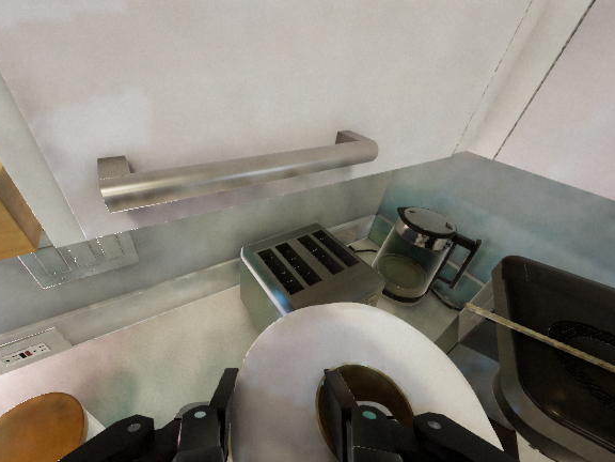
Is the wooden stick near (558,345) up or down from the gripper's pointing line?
Down
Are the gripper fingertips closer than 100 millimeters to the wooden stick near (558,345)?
No
